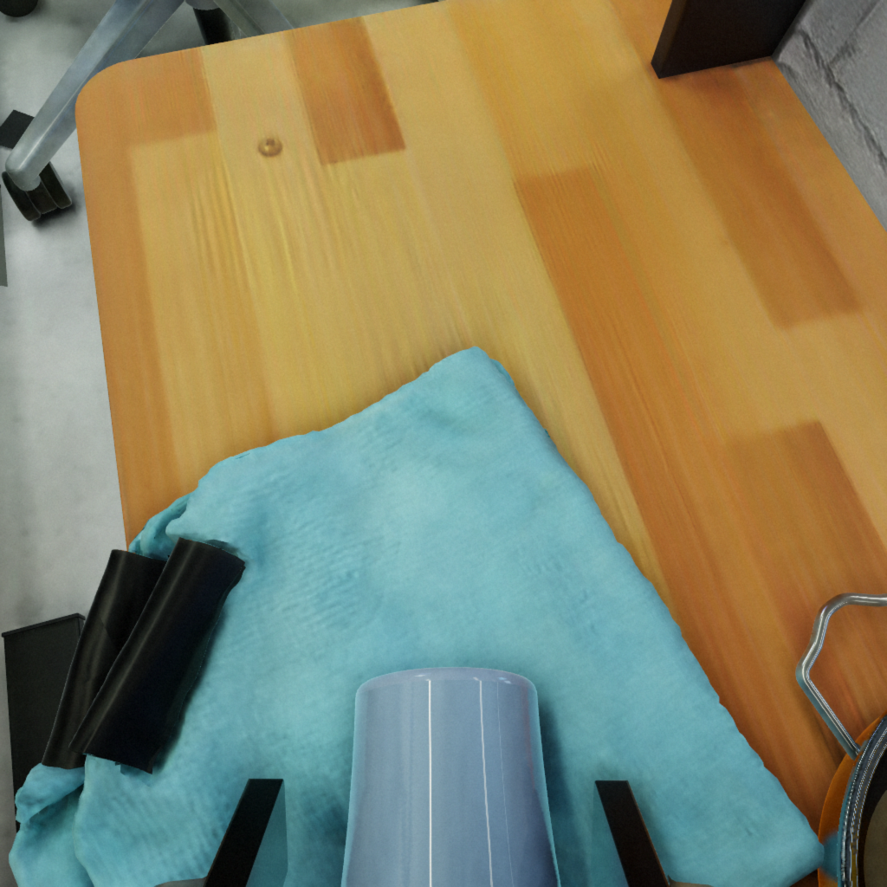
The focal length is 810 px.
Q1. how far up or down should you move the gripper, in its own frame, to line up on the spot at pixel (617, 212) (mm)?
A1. 132 up

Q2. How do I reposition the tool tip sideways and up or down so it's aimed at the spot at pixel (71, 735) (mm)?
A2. 81 left, then 9 up

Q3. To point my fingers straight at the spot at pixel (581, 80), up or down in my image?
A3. up

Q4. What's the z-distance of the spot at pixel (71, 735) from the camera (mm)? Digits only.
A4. 178

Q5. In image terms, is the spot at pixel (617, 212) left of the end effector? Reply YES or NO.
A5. NO

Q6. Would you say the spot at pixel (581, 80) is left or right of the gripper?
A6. right

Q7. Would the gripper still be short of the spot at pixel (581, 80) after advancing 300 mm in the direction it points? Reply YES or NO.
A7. NO

